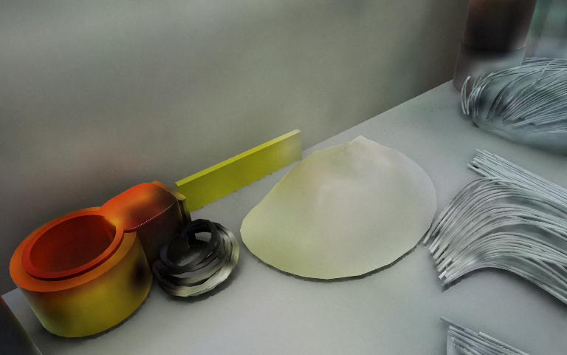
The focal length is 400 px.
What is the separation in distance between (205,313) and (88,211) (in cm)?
12.0

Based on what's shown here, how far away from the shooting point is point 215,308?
0.971ft

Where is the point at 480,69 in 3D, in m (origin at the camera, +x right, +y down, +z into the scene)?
(0.262, -0.144, 0.535)

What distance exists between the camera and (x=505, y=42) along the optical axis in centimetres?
50.9

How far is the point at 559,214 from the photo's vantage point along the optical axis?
12.86 inches

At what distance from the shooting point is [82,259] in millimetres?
326

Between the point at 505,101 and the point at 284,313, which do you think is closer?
the point at 284,313

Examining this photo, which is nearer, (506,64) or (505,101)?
(505,101)

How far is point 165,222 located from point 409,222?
197 millimetres

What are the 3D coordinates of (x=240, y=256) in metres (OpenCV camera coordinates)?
(-0.036, 0.066, 0.337)

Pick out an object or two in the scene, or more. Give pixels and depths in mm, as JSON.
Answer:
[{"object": "pale yellow rounded sheet", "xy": [343, 220], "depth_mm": 319}, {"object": "orange ring", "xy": [87, 291], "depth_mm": 259}]

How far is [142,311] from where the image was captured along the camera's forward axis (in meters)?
0.297

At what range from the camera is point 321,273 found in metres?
0.308

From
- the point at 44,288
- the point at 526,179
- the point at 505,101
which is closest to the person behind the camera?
the point at 44,288

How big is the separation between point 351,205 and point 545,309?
151mm

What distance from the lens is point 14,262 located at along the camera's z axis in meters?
0.274

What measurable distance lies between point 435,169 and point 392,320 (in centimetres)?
19.9

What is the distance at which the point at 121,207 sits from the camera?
31.2cm
